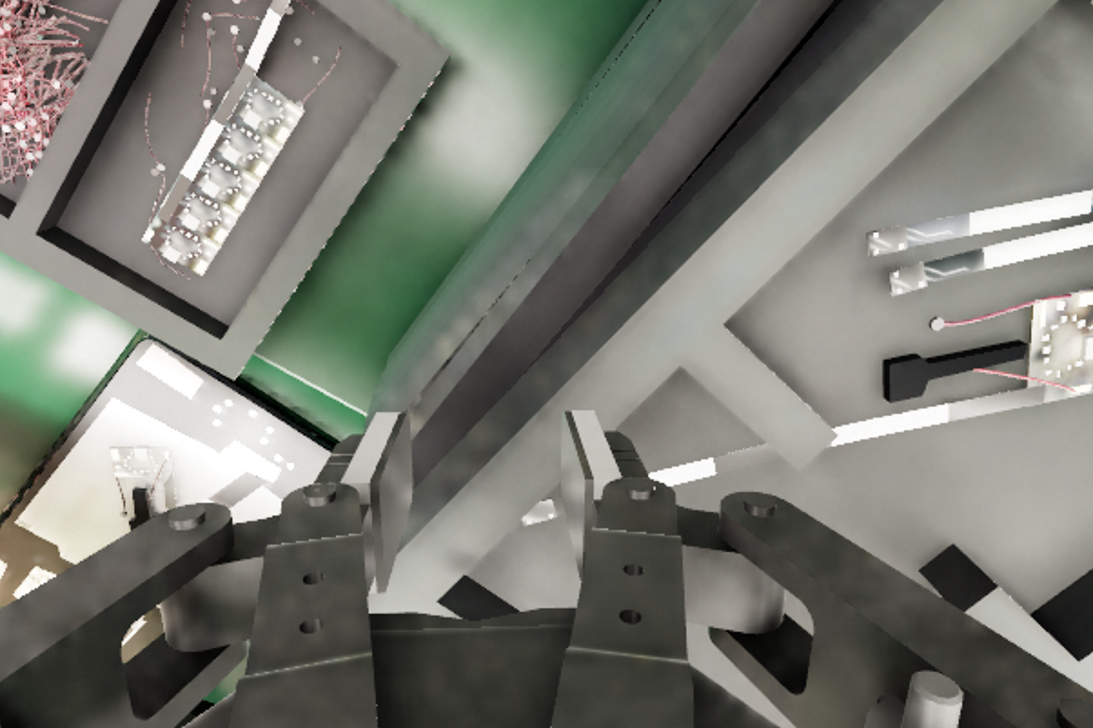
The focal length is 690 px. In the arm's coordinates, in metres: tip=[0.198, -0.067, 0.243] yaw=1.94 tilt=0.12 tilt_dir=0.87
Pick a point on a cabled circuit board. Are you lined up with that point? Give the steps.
Cabled circuit board: at (1061, 316)
Spot straight below the gripper: (466, 213)
Gap right in the picture: about 0.174 m
Gap up in the picture: about 0.014 m (measured in the arm's xy plane; from this camera angle, the point appears below the landing spot)
Picture right, in the arm's axes = (cos(yaw), sin(yaw)) = (cos(1.94), sin(1.94)) = (-0.361, 0.933)
Picture up, in the arm's axes = (-sin(yaw), cos(yaw)) = (-0.933, -0.361)
Move = gap right * picture right + gap up * picture up = 0.174 * (-0.361, 0.933) + 0.014 * (-0.933, -0.361) = (-0.076, 0.157) m
New position = tip + move = (0.198, -0.067) + (-0.076, 0.157) = (0.122, 0.090) m
Length of the move = sqrt((-0.076)^2 + 0.157^2) = 0.174 m
Lined up (within 0.02 m)? 0.174 >= 0.02, so no
